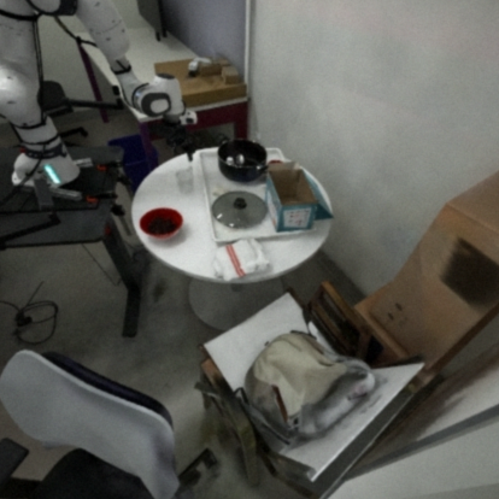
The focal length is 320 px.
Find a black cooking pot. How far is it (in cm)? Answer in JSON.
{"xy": [242, 147], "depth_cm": 166.5}
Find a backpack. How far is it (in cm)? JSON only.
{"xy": [332, 383], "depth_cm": 90.7}
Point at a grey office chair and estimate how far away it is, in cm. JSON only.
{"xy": [119, 433], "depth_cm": 61.5}
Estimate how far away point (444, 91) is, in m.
1.16
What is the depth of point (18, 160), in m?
1.16
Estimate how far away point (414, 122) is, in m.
1.30
